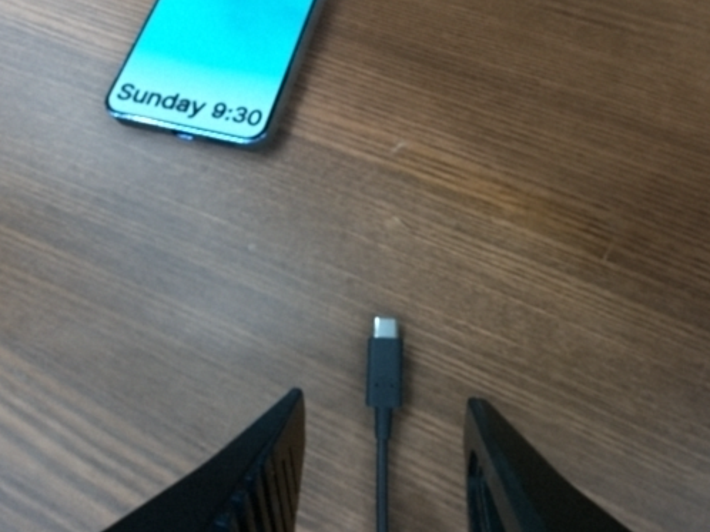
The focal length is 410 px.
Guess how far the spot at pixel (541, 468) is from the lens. Looks like 2.3 in.
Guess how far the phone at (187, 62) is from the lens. Looks like 7.0 in.
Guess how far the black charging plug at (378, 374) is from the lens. Looks like 5.1 in.
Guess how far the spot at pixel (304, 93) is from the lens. Looks like 7.0 in.
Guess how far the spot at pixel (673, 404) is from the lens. Looks like 4.9 in.
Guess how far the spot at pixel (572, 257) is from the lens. Looks like 5.7 in.
